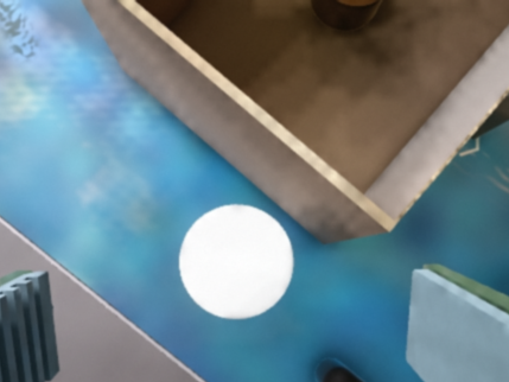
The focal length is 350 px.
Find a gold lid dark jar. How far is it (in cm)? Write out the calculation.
Pixel: (350, 16)
Endpoints: (315, 15), (374, 15)
Apparent size = 374 - 315 = 59 px
Real size ≈ 4.5 cm
Depth = focal length · real size / apparent size = 350 · 4.5 / 59 = 26.7 cm
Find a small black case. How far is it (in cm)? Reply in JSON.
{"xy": [338, 376], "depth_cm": 21.3}
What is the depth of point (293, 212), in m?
0.247
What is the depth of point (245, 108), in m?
0.156
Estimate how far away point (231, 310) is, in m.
0.150
